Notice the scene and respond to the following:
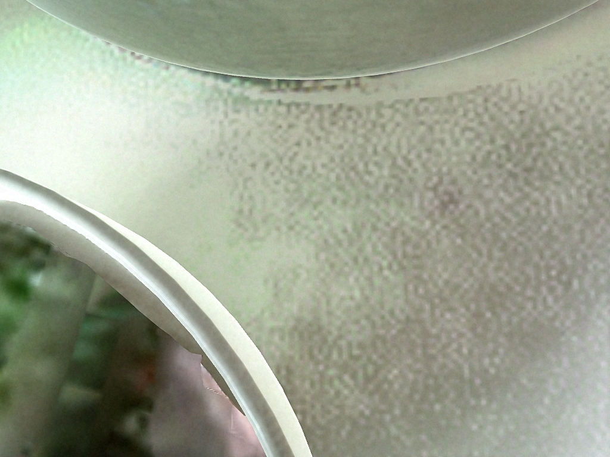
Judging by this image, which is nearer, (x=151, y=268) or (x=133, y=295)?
(x=151, y=268)

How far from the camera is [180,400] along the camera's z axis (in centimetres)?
6.9

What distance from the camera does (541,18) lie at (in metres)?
0.11

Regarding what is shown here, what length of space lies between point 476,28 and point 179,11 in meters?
0.06

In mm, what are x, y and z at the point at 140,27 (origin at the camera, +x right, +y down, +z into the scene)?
(-34, -41, 103)

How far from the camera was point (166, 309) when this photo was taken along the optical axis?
0.10 metres

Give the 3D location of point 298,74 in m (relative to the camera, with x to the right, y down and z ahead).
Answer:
(-0.002, -0.036, 0.116)

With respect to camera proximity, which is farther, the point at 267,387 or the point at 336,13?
the point at 336,13

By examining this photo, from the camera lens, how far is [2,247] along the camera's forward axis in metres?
0.08

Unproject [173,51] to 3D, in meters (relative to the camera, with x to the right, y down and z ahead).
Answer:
(-0.030, -0.040, 0.113)

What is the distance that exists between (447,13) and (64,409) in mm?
91

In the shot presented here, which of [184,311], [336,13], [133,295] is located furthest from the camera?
[133,295]

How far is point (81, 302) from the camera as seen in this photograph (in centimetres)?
7.1

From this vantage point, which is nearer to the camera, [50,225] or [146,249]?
[146,249]

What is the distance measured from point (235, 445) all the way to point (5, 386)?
34 millimetres

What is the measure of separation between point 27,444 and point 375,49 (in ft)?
0.30

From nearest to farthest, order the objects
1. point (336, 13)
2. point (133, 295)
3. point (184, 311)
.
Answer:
1. point (184, 311)
2. point (336, 13)
3. point (133, 295)

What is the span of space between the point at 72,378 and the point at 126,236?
0.02 metres

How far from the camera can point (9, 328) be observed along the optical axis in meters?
0.07

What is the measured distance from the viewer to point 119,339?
71mm

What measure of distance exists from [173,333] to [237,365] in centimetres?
5.2

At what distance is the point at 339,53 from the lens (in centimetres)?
10.4

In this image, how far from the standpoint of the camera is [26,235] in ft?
0.25
